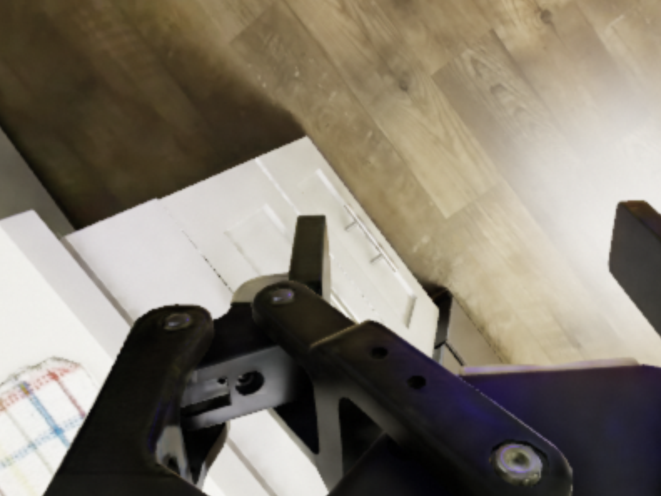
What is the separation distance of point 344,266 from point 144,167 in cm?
69.0

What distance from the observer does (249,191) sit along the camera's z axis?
0.850 m

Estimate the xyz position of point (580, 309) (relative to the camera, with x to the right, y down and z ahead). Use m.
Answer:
(0.553, 0.135, 1.282)

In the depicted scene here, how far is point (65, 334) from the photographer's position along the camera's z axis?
1.527 ft

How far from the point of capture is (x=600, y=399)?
0.087 metres

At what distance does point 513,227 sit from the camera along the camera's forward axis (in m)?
1.265

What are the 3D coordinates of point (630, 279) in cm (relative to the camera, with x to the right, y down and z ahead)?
(7.7, 0.8, 14.7)

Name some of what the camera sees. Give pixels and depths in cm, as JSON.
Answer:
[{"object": "drawer", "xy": [408, 296], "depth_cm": 116.1}]

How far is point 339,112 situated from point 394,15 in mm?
230

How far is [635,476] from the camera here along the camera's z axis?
0.075 m

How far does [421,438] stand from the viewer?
0.075 meters

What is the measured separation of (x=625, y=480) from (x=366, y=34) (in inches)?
48.86

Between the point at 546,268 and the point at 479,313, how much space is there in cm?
18.1

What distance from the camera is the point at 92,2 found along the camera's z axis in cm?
134.4

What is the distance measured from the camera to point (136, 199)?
1.465m

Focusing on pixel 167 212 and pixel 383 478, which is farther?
pixel 167 212
